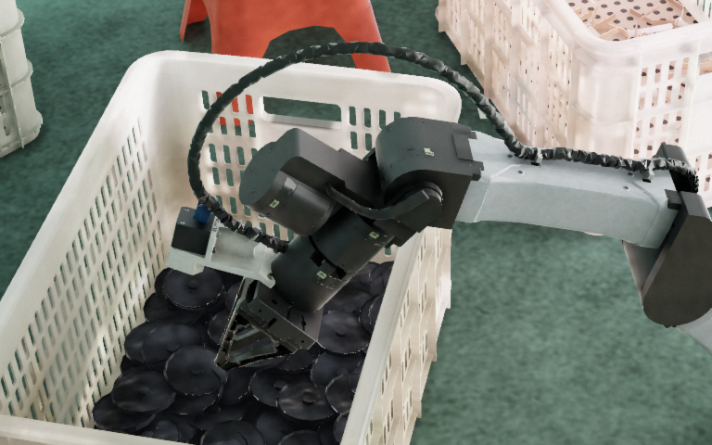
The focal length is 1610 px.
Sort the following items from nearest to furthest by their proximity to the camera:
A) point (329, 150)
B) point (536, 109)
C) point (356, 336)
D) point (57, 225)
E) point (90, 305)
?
point (329, 150) < point (57, 225) < point (90, 305) < point (356, 336) < point (536, 109)

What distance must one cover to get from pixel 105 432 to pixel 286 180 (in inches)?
10.59

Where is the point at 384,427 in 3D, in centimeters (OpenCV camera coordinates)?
(2.7, 19.4, 151.9)

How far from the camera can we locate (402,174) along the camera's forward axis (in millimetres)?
1240

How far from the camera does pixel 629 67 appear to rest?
1.72 m

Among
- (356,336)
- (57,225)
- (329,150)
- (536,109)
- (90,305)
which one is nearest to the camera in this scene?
(329,150)

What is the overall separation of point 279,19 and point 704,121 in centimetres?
54.1

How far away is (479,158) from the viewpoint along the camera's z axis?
49.92 inches

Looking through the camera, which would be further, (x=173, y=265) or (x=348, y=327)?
(x=348, y=327)

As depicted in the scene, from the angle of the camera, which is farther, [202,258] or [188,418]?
[188,418]

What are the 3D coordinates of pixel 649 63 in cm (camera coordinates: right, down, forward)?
(31.5, -17.0, 172.3)

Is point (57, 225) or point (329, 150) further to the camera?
point (57, 225)

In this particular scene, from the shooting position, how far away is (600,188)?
1.29 m

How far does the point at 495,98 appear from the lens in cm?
206.6

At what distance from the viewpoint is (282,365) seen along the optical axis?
1697 millimetres

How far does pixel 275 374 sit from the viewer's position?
5.560 ft

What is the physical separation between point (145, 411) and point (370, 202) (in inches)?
19.23

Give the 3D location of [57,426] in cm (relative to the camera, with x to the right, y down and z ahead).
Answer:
(-24.8, 17.0, 133.5)

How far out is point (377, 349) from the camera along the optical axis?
138.4 cm

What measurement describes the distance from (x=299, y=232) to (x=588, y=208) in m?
0.23

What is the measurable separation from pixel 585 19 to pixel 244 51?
0.50 metres

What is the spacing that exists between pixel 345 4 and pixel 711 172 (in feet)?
1.64

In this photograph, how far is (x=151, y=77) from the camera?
67.48 inches
